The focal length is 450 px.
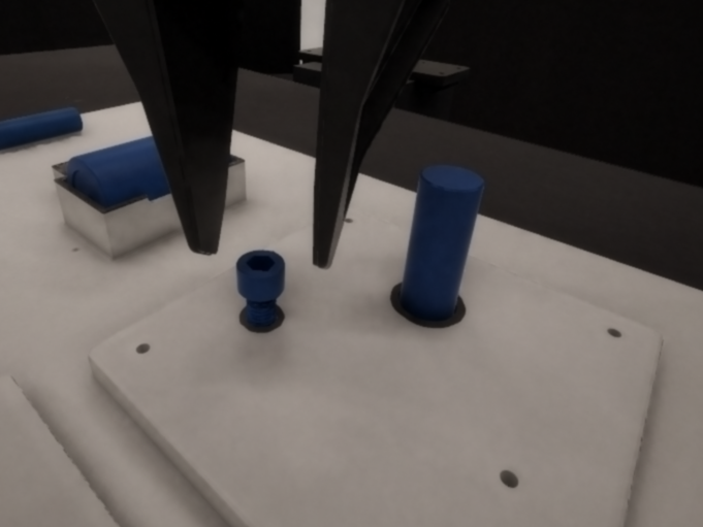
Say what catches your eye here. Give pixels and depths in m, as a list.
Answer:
- blue peg [435, 277]: 0.126 m
- thin blue cylinder [42, 131]: 0.236 m

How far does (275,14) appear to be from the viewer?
148.9cm

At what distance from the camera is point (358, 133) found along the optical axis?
0.108 meters

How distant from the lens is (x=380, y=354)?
12.2 centimetres

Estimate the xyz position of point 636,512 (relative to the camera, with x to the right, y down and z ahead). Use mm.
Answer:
(56, 49, 107)

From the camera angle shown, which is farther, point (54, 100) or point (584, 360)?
point (54, 100)

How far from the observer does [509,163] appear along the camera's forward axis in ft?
0.914

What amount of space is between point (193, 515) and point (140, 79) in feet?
0.279

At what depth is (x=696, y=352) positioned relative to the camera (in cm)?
14.8

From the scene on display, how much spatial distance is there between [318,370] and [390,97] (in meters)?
0.070

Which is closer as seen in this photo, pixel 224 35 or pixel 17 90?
pixel 224 35

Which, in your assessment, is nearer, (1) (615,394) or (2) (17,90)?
(1) (615,394)

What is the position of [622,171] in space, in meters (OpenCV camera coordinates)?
(0.156, -0.056, 0.280)

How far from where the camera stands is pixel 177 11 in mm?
75

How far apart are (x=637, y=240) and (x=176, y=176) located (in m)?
0.202

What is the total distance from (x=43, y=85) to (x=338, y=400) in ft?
1.389

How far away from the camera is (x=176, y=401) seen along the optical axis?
0.103m

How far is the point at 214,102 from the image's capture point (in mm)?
98
